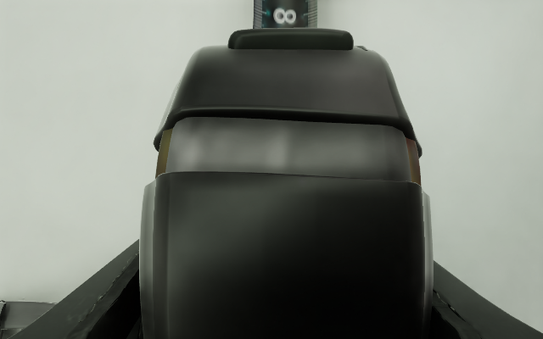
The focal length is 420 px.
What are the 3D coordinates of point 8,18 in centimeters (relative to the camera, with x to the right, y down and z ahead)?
(-10.8, -6.2, 17.2)

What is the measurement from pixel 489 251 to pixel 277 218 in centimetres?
14.2

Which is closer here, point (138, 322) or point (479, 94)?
point (138, 322)

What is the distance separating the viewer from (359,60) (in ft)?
0.231

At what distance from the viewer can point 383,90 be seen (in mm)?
65

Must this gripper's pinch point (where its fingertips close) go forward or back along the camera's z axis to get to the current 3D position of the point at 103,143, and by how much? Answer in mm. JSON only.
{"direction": "forward", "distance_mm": 69}

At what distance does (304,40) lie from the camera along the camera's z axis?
0.073 metres

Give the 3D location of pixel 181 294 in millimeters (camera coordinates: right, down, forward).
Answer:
(-12, 16, 54)

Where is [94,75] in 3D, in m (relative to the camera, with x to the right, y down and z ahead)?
(-0.072, -0.038, 0.170)

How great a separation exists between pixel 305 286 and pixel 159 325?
0.020 meters

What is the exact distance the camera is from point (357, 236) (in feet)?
0.180

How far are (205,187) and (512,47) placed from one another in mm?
172

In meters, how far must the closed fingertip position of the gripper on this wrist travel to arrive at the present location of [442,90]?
0.117

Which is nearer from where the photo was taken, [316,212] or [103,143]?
[316,212]

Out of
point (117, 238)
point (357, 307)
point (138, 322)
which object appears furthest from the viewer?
point (117, 238)

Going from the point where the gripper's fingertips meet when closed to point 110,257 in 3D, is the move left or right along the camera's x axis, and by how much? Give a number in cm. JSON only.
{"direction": "left", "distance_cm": 6.1}

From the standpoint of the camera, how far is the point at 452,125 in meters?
0.172

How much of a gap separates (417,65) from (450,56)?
1.4cm

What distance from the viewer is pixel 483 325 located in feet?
0.189

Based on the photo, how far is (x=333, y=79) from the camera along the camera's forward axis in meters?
0.066

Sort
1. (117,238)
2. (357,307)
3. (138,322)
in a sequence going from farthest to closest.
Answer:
(117,238) > (138,322) > (357,307)

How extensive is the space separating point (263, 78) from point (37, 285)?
140mm

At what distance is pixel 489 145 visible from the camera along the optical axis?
0.561 feet

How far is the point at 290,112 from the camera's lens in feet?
0.200

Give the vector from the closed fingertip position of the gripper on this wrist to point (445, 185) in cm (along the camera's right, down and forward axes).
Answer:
(7.1, -1.4, 7.1)

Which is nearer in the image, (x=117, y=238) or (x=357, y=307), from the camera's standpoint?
(x=357, y=307)
